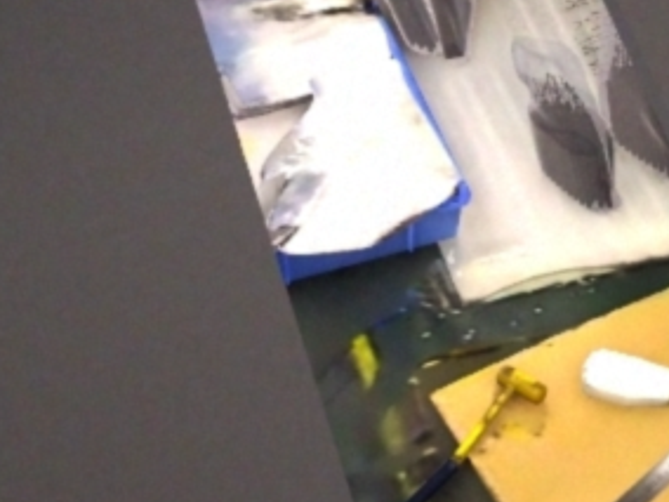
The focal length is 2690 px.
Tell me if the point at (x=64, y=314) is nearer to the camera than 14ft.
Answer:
Yes
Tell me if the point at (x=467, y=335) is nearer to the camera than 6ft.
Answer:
No
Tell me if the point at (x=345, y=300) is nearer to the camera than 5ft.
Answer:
No
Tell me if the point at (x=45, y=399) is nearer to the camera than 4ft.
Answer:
No
